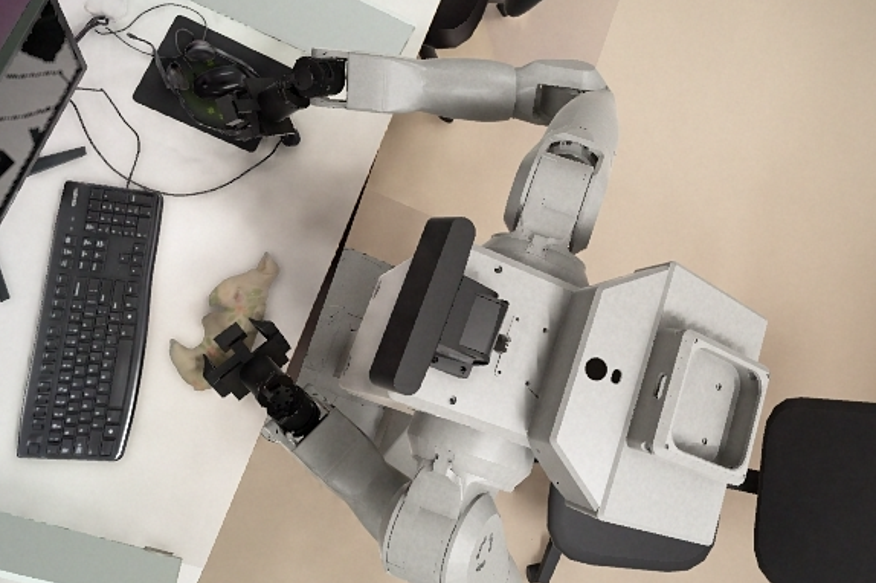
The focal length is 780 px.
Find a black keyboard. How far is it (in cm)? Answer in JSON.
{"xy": [107, 336], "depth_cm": 128.6}
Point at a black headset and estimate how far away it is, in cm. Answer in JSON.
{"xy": [174, 72], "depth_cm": 135.3}
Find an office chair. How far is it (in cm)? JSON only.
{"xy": [826, 504], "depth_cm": 172.0}
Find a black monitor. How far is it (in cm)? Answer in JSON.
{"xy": [22, 87], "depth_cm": 105.5}
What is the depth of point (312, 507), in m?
2.084
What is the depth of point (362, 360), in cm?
103.7
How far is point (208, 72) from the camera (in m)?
1.395
